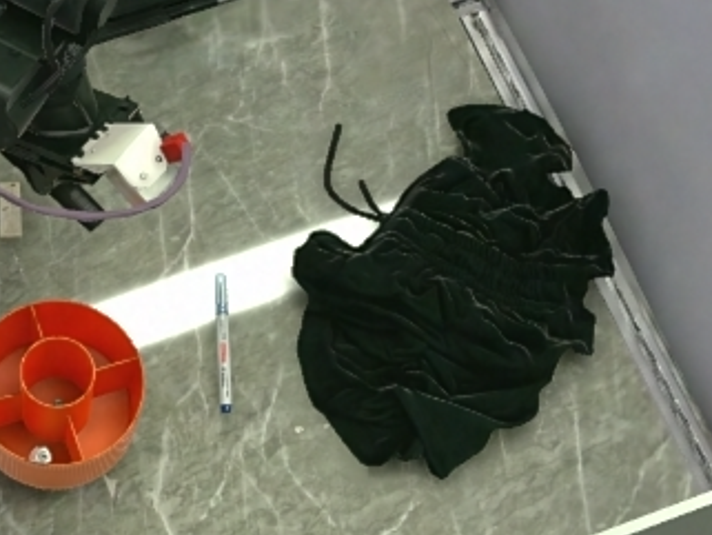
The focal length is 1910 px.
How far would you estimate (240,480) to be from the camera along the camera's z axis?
170.3 cm

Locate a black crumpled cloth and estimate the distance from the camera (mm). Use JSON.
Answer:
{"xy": [524, 254], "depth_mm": 1782}

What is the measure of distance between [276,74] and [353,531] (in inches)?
18.10

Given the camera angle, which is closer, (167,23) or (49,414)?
(49,414)

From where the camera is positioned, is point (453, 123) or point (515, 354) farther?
point (453, 123)

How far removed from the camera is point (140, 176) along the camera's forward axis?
4.882ft

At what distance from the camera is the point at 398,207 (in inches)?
71.50

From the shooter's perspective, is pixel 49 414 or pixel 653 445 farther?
pixel 653 445

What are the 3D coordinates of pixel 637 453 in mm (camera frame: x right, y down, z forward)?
(257, 170, 1774)

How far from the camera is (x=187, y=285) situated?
1.766 metres

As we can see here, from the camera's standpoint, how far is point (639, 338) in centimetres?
184.3

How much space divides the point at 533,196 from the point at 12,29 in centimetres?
59.0

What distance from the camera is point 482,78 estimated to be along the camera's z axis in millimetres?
1901

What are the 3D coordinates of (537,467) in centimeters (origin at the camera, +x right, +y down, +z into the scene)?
(16.5, 18.1, 175.3)

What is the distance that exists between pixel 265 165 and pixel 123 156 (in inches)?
13.99

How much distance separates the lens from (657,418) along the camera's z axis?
179.0 cm

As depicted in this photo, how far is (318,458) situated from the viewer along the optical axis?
5.650 feet

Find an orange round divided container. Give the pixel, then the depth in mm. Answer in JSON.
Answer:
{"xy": [21, 414], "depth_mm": 1652}

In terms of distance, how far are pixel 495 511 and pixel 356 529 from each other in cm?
12.9
